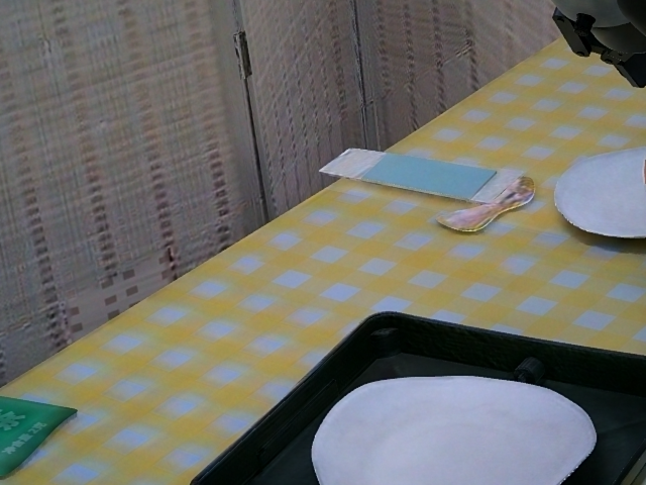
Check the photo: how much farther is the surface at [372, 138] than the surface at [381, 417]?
It's 3.3 ft farther away.
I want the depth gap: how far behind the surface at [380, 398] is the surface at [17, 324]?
Depth difference is 1.3 ft.
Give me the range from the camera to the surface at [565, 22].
I'd estimate 3.4 ft.
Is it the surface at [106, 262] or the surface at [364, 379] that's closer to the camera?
Looks like the surface at [364, 379].
